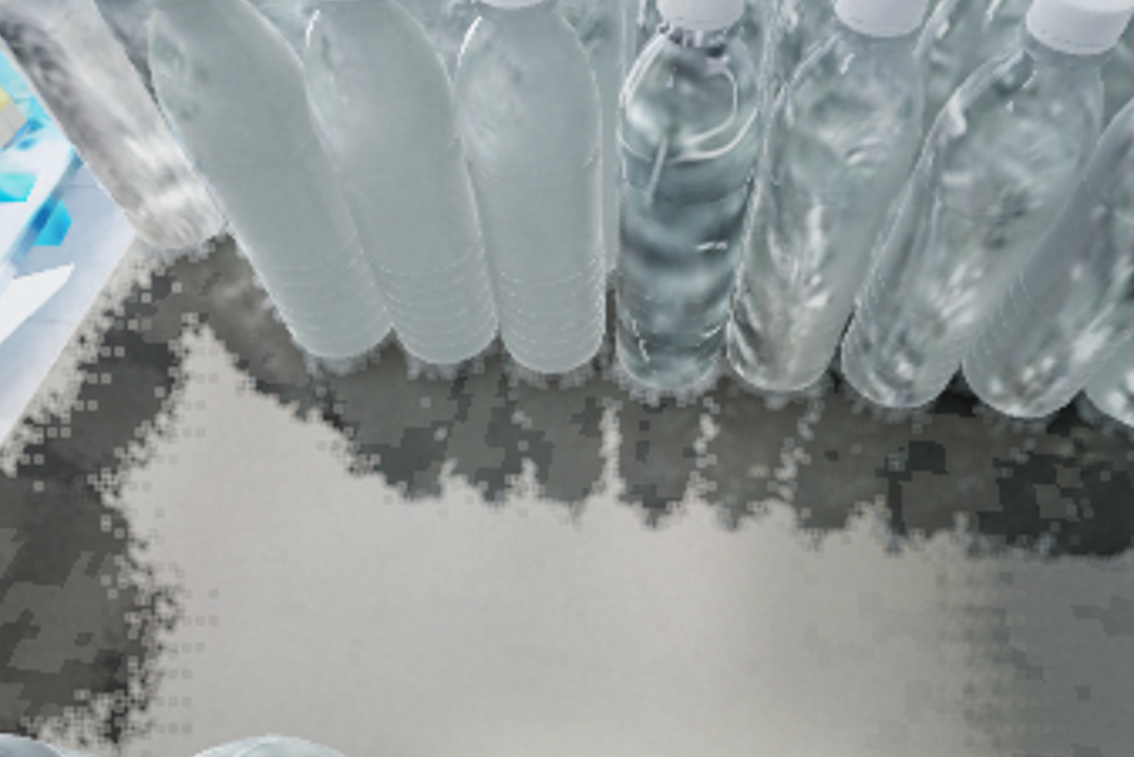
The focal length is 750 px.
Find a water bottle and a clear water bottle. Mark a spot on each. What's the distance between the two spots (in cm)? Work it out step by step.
Water bottle: pixel (856, 109), depth ~ 26.0 cm
Clear water bottle: pixel (684, 82), depth ~ 25.7 cm
Offset in the image plane ~ 6.0 cm
Depth offset = 26.0 - 25.7 = 0.3 cm
Straight-line distance = sqrt(offset in the image plane**2 + depth offset**2) = sqrt(6.0**2 + 0.3**2) = 6.0 cm
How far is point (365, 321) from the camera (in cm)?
39.4
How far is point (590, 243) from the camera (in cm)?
33.9
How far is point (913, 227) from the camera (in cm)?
31.0
